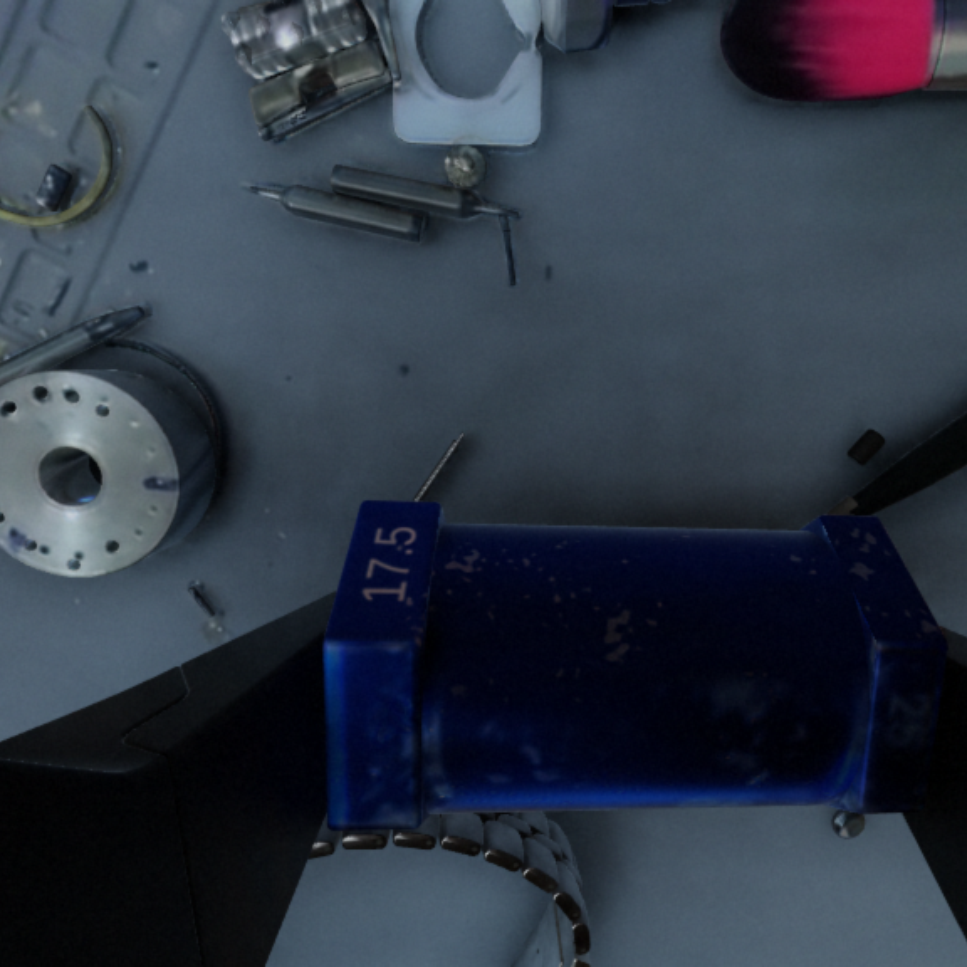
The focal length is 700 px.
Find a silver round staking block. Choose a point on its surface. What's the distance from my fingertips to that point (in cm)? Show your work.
Where the fingertips would meet: pixel (599, 621), depth ≈ 11.1 cm
Silver round staking block: pixel (114, 521), depth ≈ 10.9 cm
Forward = object depth − fingertip depth = 10.9 − 11.1 = -0.2 cm
Right of the fingertips ≈ -7.5 cm
Down from the fingertips ≈ -1.6 cm
Straight-line distance = √(forward² + right² + down²) = √((-0.2)² + (-7.5)² + (-1.6)²) = 7.7 cm
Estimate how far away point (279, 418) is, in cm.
12.2
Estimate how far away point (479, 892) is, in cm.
14.0
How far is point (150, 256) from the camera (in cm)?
11.6
